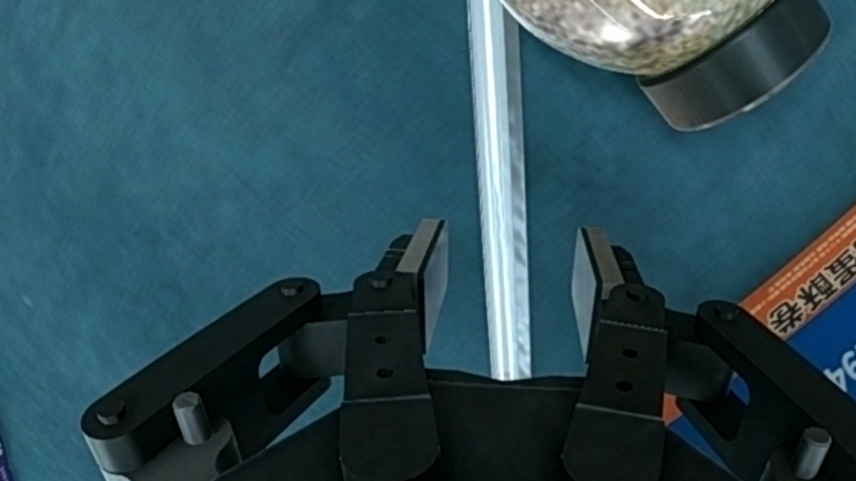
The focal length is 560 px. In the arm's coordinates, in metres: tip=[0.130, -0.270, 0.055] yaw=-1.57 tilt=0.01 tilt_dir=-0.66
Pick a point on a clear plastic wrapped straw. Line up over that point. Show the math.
Clear plastic wrapped straw: at (509, 226)
Spot straight below the gripper: (513, 195)
Offset right in the image ≈ -0.001 m
Offset up in the image ≈ -0.012 m
Image right, in the arm's axes = (cos(yaw), sin(yaw)) = (cos(-1.57), sin(-1.57)) = (0.001, -1.000)
Image up, in the arm's axes = (-sin(yaw), cos(yaw)) = (1.000, 0.001)
Move = offset right × image right + offset up × image up = -0.001 × (0.001, -1.000) + (-0.012) × (1.000, 0.001) = (-0.012, 0.001) m
Goal = tip + move = (0.130, -0.270) + (-0.012, 0.001) = (0.118, -0.269) m
Length of the move = √((-0.012)² + 0.001²) = 0.012 m
Lined up before moving (within 0.02 m)? 0.012 < 0.02, so yes
